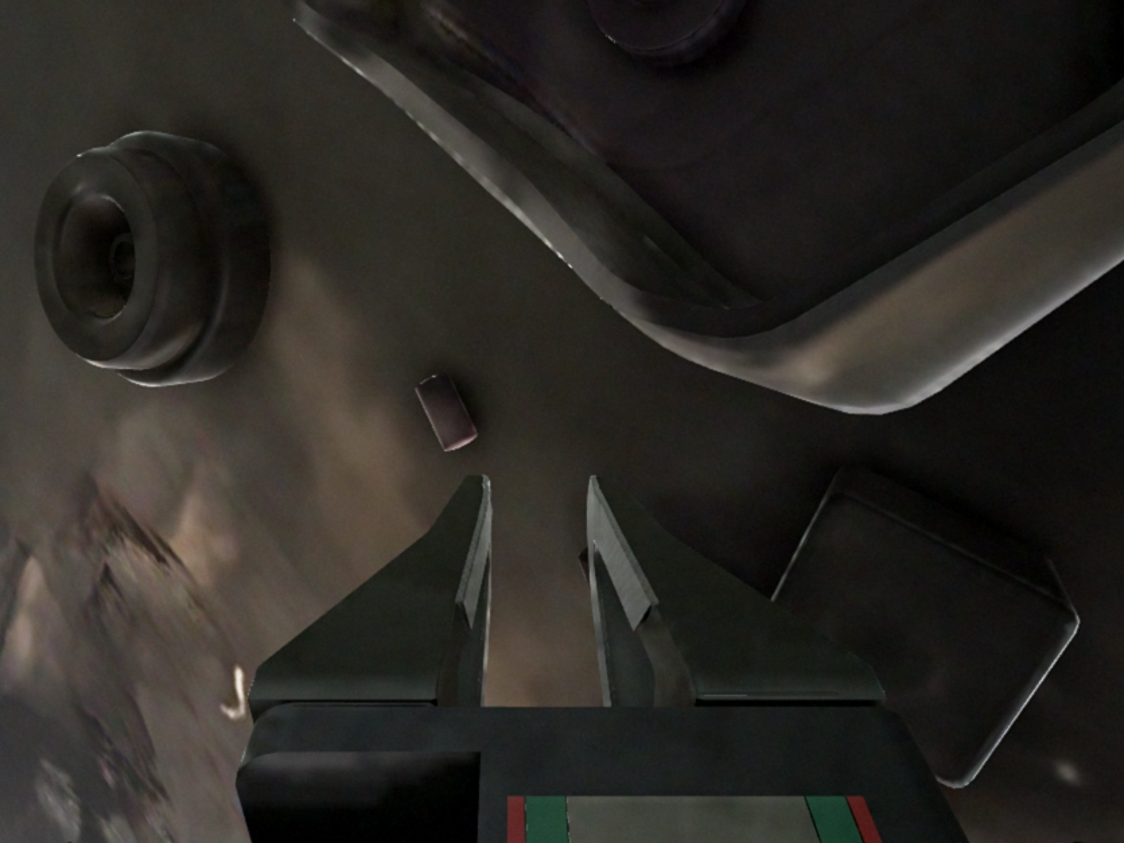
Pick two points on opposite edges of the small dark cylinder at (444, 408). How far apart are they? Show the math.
Physical size: about 2.8 cm
Edges: (429, 377), (462, 445)
Size in pixels = sqrt((462 - 429)^2 + (445 - 377)^2) = 76 px
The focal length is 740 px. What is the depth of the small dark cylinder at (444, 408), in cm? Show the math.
Distance from the camera = focal length * physical size / size in pixels = 740 * 2.8 / 76 = 27.3 cm
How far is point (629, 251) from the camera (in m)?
0.21
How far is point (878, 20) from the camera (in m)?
0.20
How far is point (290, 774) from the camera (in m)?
0.07
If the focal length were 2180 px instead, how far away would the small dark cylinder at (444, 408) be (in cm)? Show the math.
Distance from the camera = focal length * physical size / size in pixels = 2180 * 2.8 / 76 = 80.3 cm
